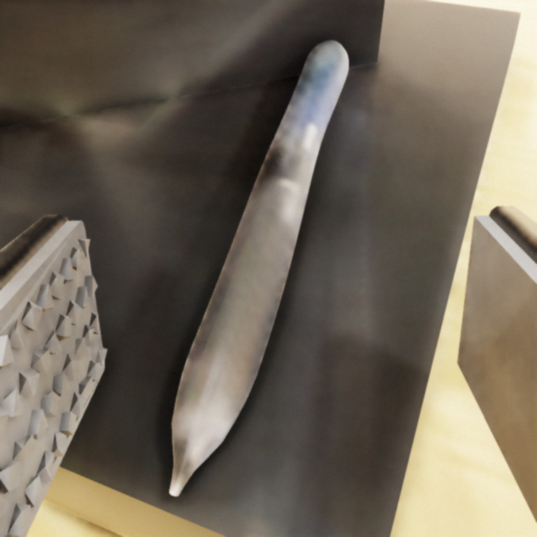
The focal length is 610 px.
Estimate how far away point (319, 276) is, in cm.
12.4
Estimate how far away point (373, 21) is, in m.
0.19
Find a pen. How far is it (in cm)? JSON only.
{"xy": [205, 407], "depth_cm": 9.0}
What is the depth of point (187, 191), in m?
0.15
